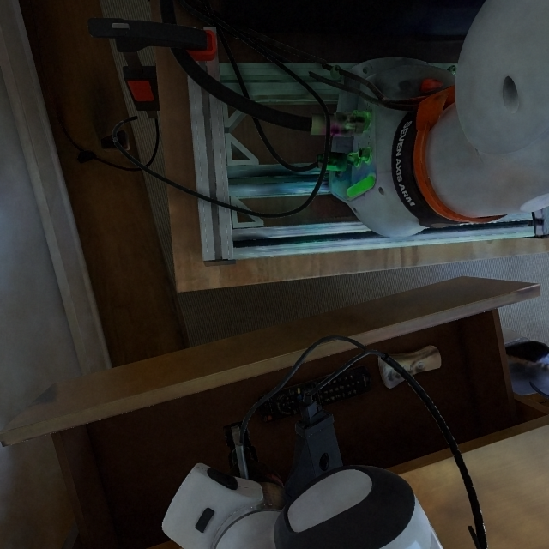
[request] Tell me how far into the scene the spot at (99, 301) sits, measured from the camera. Measure in centimeters.
[reply] 122.4 centimetres
[request] Tell me how far into the scene the spot at (46, 122) sits, measured from the camera. Measure in centimeters.
[reply] 116.6 centimetres
[request] Tell me how far into the scene the spot at (403, 442) sits, measured from the camera. Measure in centimeters.
[reply] 81.6 centimetres
